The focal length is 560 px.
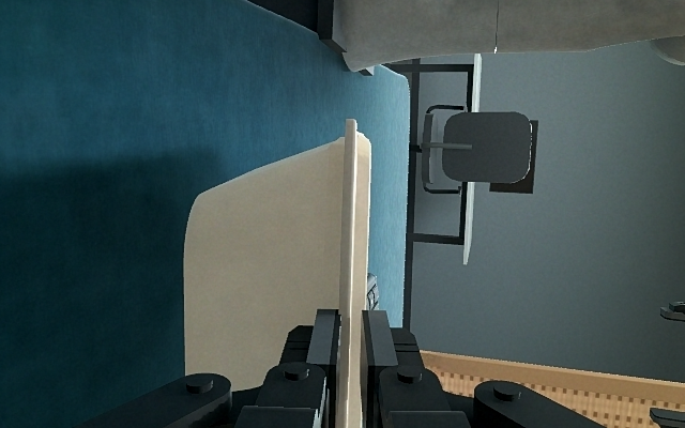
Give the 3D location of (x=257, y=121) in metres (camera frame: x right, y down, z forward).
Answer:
(-0.056, -0.061, 0.367)

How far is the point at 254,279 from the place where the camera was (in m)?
0.17

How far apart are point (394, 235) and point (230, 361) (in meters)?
0.76

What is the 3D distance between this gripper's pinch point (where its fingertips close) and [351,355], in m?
0.01

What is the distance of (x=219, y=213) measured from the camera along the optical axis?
17.4 cm

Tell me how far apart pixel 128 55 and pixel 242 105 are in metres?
0.11

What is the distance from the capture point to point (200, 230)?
0.573 ft

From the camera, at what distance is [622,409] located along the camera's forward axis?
1.03 m

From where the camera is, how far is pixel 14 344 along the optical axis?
18.8 centimetres

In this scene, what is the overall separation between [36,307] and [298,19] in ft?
1.22

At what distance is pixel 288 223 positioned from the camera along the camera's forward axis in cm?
16.2

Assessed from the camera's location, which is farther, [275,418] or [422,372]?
[422,372]

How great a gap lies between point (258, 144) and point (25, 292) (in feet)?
0.66

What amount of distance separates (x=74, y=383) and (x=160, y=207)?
0.09 m

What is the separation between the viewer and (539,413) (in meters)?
0.10

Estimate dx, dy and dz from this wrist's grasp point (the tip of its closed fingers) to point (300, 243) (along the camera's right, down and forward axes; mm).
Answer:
(-14, -29, 8)

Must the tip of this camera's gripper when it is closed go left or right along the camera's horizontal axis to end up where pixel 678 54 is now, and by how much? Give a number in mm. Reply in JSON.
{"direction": "right", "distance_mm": 314}

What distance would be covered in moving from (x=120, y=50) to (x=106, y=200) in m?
0.06

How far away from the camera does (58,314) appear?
0.678 ft

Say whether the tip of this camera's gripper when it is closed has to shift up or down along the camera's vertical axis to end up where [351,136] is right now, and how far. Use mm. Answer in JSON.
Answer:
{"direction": "up", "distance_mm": 60}

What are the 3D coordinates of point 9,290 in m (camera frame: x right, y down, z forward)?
(-0.110, 0.025, 0.185)

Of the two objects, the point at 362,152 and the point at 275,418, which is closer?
the point at 275,418

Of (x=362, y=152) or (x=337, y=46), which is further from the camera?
(x=337, y=46)

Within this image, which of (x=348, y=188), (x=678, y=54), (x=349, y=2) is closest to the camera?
(x=348, y=188)

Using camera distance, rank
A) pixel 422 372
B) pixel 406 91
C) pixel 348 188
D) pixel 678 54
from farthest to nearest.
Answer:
1. pixel 406 91
2. pixel 678 54
3. pixel 348 188
4. pixel 422 372

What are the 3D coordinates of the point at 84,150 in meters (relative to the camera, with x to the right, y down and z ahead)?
(-0.099, -0.024, 0.214)

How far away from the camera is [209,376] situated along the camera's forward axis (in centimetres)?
10.9
